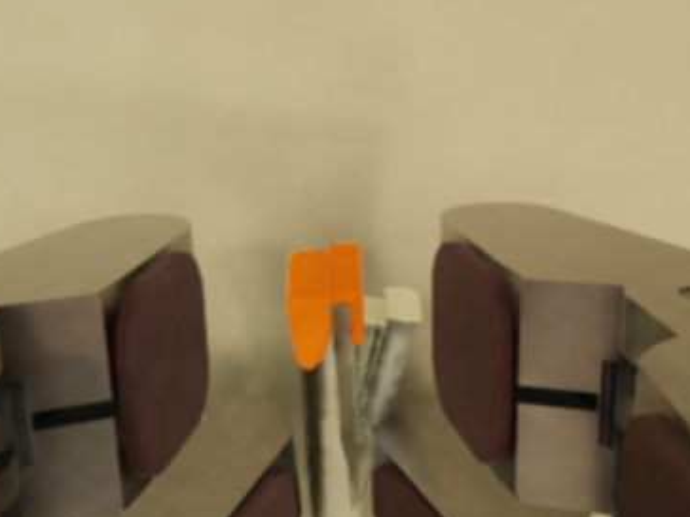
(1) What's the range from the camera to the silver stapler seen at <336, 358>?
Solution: about 8.3 inches
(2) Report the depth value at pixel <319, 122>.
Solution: about 9.1 inches
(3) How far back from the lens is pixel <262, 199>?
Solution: about 9.4 inches
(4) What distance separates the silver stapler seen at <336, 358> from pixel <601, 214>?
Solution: about 3.2 inches
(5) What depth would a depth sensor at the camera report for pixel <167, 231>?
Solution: about 6.2 inches
